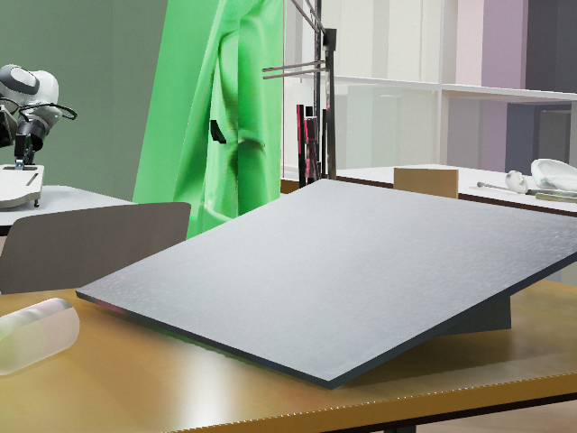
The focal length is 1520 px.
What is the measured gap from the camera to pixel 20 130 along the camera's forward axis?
3940mm

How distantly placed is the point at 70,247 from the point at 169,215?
24.7 cm

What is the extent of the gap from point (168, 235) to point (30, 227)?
1.140 ft

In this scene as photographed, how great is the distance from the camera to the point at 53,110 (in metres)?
3.943

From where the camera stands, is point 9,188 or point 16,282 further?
point 9,188

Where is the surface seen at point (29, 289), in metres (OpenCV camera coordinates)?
(-0.535, 0.150, 3.131)

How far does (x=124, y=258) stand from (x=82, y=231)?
0.461ft

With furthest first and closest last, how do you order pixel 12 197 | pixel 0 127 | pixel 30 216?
1. pixel 0 127
2. pixel 12 197
3. pixel 30 216

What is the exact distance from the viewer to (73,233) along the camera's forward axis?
3112 mm

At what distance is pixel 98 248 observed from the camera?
3165mm

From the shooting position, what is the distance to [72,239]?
10.233 ft

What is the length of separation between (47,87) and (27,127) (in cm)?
15.3

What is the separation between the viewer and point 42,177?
382.1 cm

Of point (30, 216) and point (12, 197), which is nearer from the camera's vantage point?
point (30, 216)

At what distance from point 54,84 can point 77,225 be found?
104.2cm

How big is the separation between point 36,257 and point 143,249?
0.254 metres

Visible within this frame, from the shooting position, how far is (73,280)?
3.170 m

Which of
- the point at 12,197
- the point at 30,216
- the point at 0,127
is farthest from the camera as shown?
the point at 0,127

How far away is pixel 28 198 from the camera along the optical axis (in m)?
3.682

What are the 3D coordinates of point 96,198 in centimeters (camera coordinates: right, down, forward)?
(-49.9, -4.8, 393.4)

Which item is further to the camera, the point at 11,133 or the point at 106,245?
the point at 11,133

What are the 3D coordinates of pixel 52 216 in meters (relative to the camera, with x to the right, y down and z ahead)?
(-0.477, 0.001, 3.071)

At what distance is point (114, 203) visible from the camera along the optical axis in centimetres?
382.8
